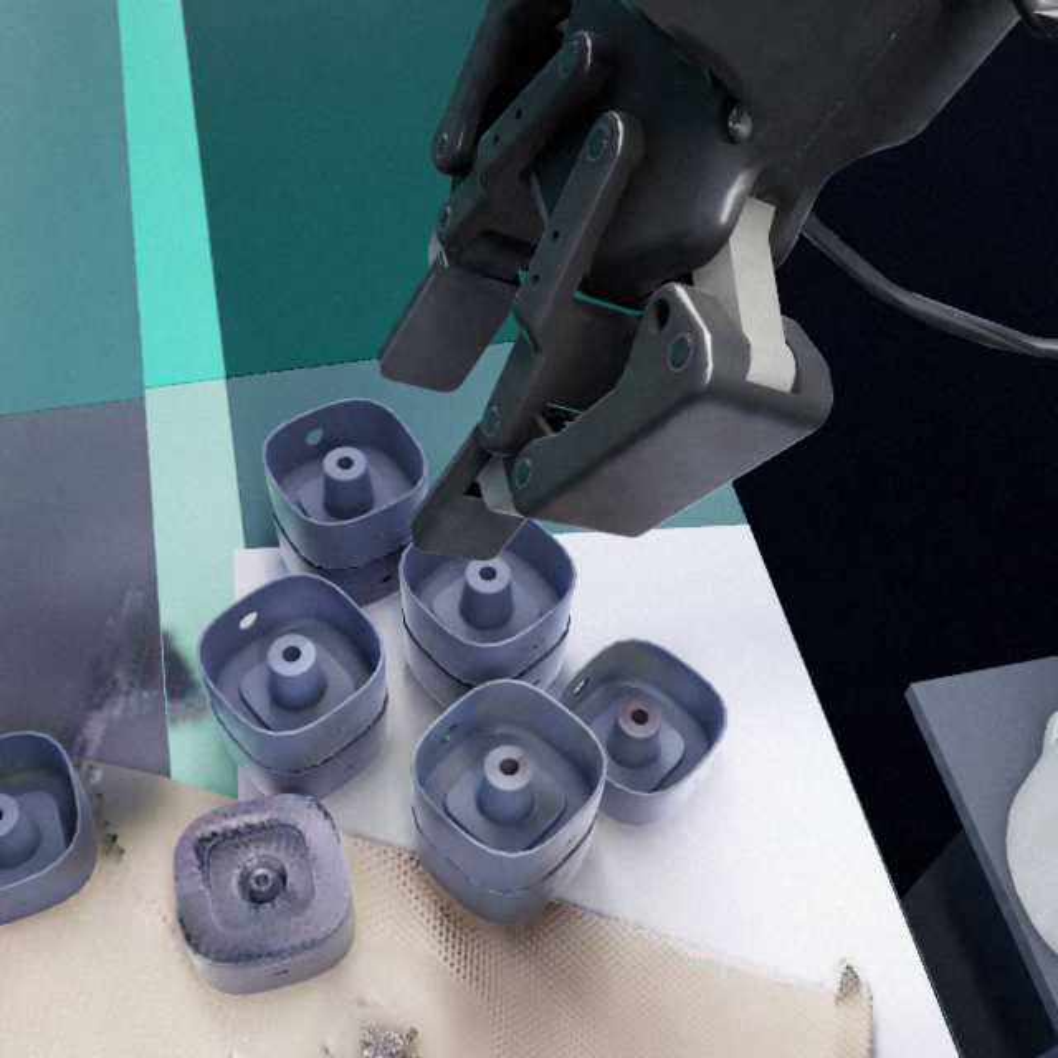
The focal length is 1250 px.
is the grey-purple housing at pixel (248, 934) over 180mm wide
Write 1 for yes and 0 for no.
0

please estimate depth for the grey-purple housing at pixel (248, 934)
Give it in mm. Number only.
566

